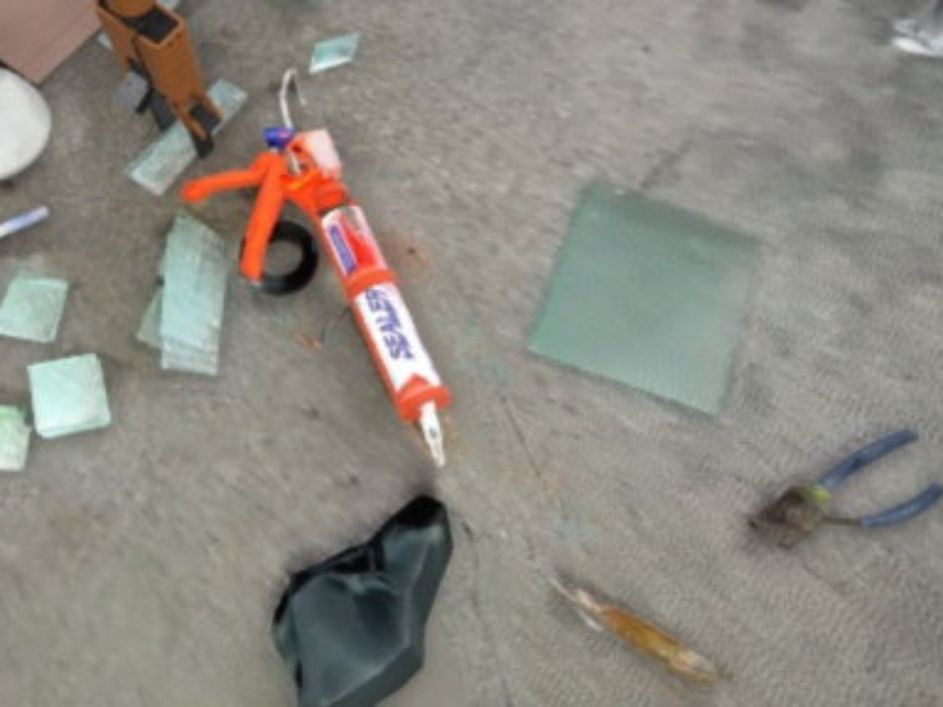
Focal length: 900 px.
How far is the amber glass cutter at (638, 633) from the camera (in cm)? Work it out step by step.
Physical span ≈ 17.1 cm
Endpoints: (550, 578), (717, 682)
Span in pixels = sqrt((717 - 550)^2 + (682 - 578)^2) = 197 px
Distance = focal length * physical span / span in pixels = 900 * 17.1 / 197 = 78.1 cm
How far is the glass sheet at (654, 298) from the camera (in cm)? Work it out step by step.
Physical span ≈ 19.9 cm
Endpoints: (557, 265), (738, 328)
Span in pixels = sqrt((738 - 557)^2 + (328 - 265)^2) = 192 px
Distance = focal length * physical span / span in pixels = 900 * 19.9 / 192 = 93.3 cm
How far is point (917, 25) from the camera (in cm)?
106.0
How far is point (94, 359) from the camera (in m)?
0.891
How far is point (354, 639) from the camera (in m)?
0.784
